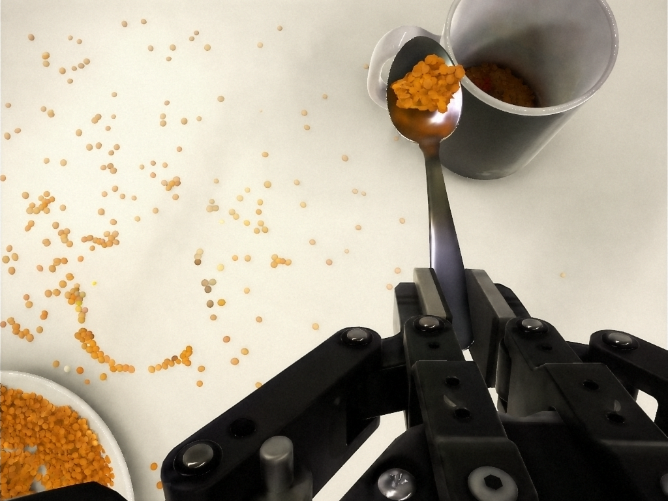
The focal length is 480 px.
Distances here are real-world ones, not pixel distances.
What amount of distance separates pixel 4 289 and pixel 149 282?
0.331ft

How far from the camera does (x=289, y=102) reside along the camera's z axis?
1.162 feet

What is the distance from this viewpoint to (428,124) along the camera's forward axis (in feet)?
0.672

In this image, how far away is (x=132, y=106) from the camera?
1.174 feet

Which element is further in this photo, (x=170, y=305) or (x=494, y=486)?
(x=170, y=305)

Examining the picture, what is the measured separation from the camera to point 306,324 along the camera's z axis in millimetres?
320

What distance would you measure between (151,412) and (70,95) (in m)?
0.241

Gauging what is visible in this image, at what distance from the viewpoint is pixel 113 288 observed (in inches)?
12.97

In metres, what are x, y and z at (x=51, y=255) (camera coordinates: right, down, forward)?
(-0.197, 0.003, 0.336)

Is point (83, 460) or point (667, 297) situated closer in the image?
point (83, 460)

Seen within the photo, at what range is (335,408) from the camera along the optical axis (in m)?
0.101

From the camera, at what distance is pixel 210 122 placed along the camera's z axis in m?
0.353

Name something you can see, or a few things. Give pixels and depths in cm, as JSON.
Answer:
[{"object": "plate", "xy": [25, 381], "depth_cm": 30.0}]

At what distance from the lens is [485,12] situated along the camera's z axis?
0.936 feet

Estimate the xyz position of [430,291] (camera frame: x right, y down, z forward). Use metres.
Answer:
(0.029, 0.012, 0.142)

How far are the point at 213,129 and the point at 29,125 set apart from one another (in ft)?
0.453

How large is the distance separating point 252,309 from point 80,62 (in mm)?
234

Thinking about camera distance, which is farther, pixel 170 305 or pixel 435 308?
pixel 170 305
